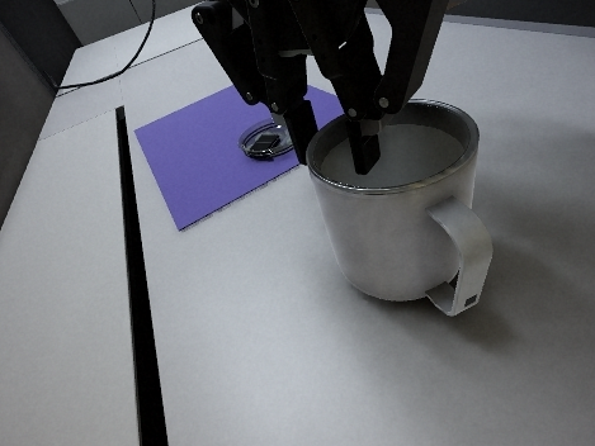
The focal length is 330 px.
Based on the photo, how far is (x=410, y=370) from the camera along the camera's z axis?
178 millimetres

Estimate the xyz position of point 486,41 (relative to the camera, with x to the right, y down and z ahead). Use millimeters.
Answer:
(267, -258, 460)

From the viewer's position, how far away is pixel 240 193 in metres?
0.341

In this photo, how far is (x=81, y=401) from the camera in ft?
0.722

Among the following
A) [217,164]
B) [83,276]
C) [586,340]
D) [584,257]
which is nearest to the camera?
[586,340]

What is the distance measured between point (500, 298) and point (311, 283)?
119 mm

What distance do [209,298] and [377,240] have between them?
146mm

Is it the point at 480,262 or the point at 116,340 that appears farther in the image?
the point at 116,340

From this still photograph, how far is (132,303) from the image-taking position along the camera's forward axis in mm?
283

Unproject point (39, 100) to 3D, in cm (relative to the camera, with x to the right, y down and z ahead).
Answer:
(-60.6, -29.0, 80.0)

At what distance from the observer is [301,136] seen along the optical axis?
0.697 feet

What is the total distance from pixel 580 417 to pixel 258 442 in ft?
0.498

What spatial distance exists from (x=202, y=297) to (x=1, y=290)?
22.8 cm

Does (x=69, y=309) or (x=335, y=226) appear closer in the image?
(x=335, y=226)

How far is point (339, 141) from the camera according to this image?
20.9 cm

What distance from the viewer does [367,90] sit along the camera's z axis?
16.0 cm

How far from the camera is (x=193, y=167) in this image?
1.335ft
